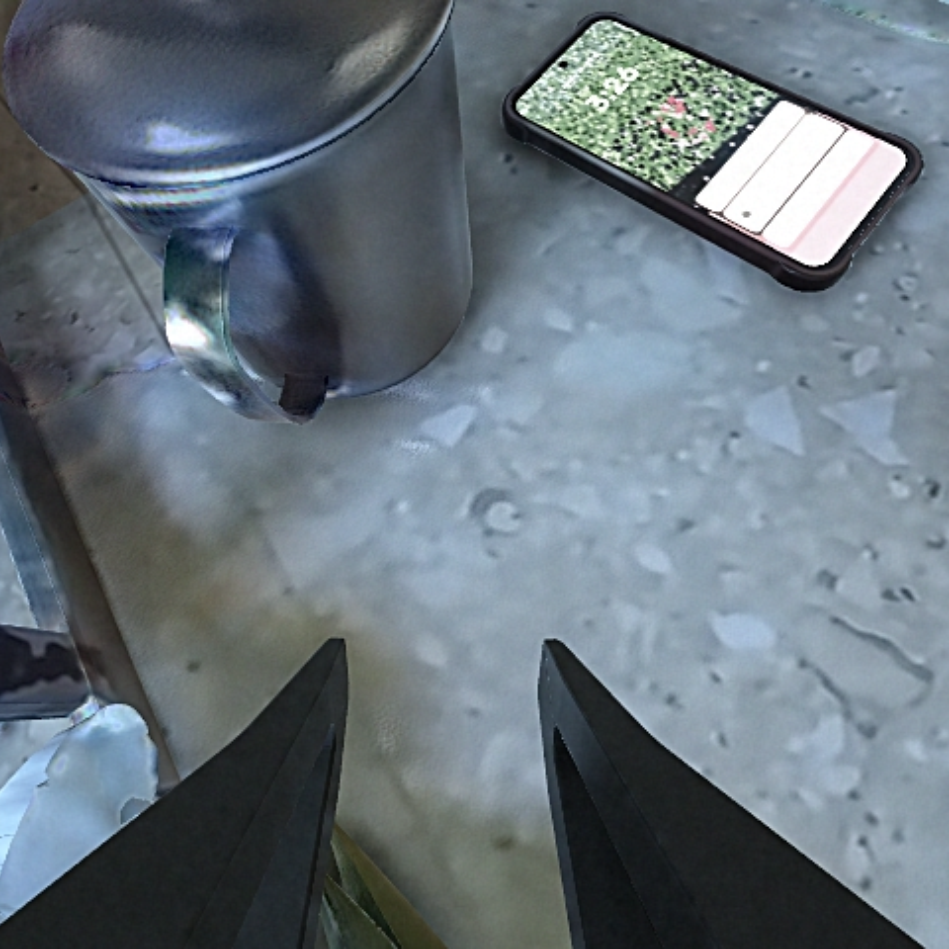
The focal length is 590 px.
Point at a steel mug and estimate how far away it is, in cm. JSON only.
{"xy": [333, 281], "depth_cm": 17.5}
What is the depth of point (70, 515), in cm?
24.2
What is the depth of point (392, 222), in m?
0.168
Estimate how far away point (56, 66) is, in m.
0.146
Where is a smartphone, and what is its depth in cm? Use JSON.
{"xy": [675, 153], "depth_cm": 25.7}
